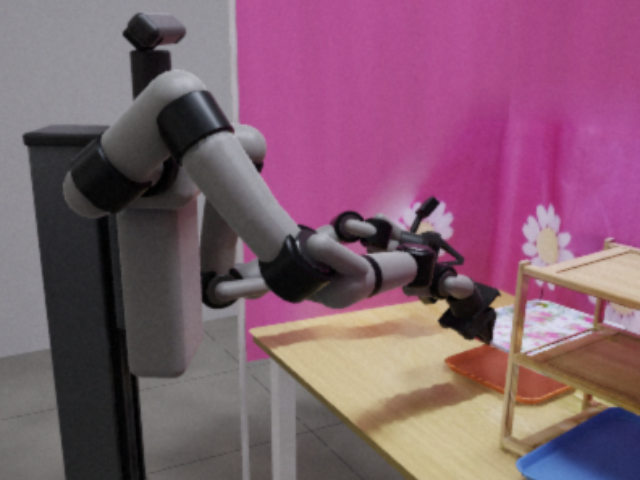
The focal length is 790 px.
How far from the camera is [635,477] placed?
43.11 inches

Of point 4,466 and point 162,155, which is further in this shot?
point 4,466

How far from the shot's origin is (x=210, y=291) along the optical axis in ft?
4.77

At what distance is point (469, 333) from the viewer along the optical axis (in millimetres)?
1319

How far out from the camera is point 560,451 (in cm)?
116.2

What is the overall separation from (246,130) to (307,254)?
17.78 inches

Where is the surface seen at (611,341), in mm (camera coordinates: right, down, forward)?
(460, 161, 1233)

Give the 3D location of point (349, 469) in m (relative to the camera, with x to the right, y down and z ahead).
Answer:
(0.096, 0.742, 2.508)

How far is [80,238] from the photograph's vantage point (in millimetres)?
1221

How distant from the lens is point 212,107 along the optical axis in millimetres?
1011

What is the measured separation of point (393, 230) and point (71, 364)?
0.67 m

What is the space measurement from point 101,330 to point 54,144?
0.30 meters

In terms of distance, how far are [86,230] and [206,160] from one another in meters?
0.33

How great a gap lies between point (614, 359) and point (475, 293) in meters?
0.25

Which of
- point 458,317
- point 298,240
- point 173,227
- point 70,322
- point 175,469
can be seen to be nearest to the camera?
point 298,240

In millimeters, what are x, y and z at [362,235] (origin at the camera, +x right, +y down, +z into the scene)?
(84, -9, 1540)

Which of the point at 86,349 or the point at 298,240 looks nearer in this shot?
the point at 298,240

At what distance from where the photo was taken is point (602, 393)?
105.3 centimetres

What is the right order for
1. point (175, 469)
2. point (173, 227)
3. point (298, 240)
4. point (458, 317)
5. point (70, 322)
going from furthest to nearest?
point (175, 469) → point (458, 317) → point (70, 322) → point (173, 227) → point (298, 240)

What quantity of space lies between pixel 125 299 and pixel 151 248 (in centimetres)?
9.8

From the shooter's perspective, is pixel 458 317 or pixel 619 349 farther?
pixel 458 317

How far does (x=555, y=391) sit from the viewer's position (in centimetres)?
137.1

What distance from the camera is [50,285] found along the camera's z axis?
1245mm
